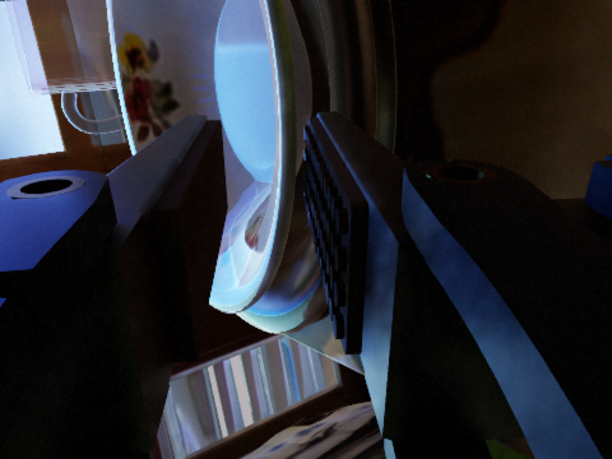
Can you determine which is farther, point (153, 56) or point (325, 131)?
point (153, 56)

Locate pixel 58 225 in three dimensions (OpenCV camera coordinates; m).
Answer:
(-0.017, 0.000, 0.031)

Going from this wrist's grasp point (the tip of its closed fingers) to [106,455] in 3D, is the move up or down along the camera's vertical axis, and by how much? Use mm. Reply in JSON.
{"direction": "down", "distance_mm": 35}

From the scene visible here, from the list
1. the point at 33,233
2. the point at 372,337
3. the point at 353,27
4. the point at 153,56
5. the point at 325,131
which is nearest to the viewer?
the point at 33,233

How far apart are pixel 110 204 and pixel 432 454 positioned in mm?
39

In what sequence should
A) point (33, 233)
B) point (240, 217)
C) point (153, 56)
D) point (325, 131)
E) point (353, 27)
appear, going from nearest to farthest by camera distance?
point (33, 233)
point (325, 131)
point (353, 27)
point (240, 217)
point (153, 56)

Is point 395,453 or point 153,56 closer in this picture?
point 395,453

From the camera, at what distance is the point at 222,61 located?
0.231 meters

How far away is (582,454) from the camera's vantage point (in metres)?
0.016

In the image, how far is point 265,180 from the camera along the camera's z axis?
0.220m

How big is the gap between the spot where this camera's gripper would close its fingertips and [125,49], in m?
0.195

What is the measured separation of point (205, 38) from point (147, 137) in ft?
0.214

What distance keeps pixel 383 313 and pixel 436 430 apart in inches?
0.52

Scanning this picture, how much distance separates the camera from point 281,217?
0.133m

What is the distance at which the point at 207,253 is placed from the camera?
0.069m

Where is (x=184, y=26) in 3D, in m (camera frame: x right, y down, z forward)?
(-0.062, -0.103, 0.235)

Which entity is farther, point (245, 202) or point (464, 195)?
point (245, 202)

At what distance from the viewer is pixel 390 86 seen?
0.401ft

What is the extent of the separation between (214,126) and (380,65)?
55 millimetres

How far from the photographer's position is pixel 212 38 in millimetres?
234

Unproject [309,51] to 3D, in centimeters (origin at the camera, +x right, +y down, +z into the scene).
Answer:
(0.1, -7.1, 18.6)

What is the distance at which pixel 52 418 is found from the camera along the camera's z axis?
42 mm

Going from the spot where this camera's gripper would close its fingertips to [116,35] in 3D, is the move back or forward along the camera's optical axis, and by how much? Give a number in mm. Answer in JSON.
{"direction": "forward", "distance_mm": 150}

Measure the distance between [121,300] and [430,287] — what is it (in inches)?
1.03

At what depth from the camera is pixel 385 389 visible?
0.045 metres

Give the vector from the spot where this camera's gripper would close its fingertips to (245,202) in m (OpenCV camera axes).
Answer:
(-0.021, 0.000, 0.127)

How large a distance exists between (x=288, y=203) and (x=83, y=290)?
0.094 m
